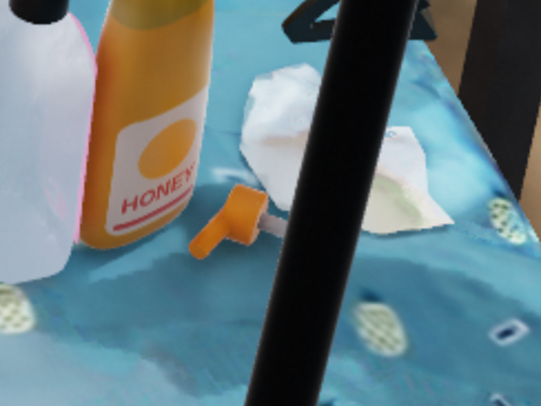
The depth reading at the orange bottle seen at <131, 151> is 2.96 meters.
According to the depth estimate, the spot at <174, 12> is 2.90 meters from the camera.
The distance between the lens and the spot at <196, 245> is 2.99 meters.
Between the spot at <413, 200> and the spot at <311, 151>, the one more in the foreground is the spot at <311, 151>.
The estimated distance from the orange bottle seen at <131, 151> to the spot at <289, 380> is 0.52 meters.
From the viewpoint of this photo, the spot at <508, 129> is 3.67 meters away.
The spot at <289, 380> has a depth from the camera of 2.45 meters.
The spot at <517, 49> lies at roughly 3.61 meters from the camera.
